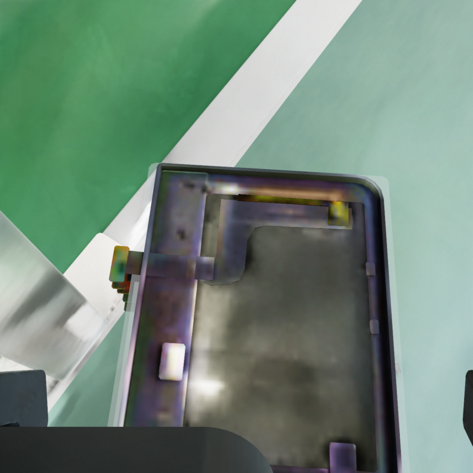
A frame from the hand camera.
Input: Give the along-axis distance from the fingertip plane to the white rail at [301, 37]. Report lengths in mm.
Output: 343 millimetres
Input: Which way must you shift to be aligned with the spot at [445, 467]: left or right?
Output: right
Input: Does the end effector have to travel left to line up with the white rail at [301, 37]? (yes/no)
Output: no
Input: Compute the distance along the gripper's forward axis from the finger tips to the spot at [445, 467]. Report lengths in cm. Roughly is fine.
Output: 16 centimetres
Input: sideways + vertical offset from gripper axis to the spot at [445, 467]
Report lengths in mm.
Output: 119 millimetres to the right, then 122 millimetres down
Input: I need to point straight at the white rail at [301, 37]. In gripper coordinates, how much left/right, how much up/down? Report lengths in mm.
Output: 52 millimetres to the right, then 167 millimetres up
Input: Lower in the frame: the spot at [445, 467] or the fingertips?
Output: the spot at [445, 467]
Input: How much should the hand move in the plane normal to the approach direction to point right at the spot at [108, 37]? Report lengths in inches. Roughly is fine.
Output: 5 inches to the left, then 7 inches up
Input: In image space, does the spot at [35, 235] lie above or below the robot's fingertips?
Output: above
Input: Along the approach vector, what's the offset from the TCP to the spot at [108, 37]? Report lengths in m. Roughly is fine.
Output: 0.35 metres
